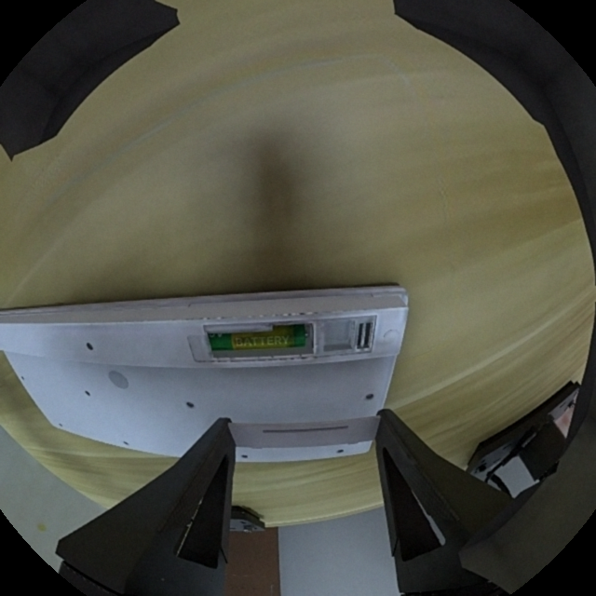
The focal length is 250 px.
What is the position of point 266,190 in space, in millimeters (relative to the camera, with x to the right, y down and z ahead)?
(-11, -39, 85)

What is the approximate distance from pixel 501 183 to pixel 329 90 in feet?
0.30

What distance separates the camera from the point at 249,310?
0.09 meters

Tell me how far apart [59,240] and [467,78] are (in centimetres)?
20.6

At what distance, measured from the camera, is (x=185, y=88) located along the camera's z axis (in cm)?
6.4

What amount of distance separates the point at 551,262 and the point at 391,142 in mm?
139

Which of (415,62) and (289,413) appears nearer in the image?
(415,62)

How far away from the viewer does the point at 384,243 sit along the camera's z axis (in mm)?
96

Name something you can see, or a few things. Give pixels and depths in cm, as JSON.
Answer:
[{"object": "battery cover", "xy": [240, 430], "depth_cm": 8.8}]

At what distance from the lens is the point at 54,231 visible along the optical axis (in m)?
0.08

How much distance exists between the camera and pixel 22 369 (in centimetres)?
10.4

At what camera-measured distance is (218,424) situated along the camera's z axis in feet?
0.28

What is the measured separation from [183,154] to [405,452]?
12.5 cm

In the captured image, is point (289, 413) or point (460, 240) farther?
point (289, 413)

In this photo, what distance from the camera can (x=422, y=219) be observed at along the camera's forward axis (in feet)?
0.30

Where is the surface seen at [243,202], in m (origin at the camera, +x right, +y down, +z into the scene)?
(-0.020, -0.035, 0.086)

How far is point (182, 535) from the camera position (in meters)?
0.18
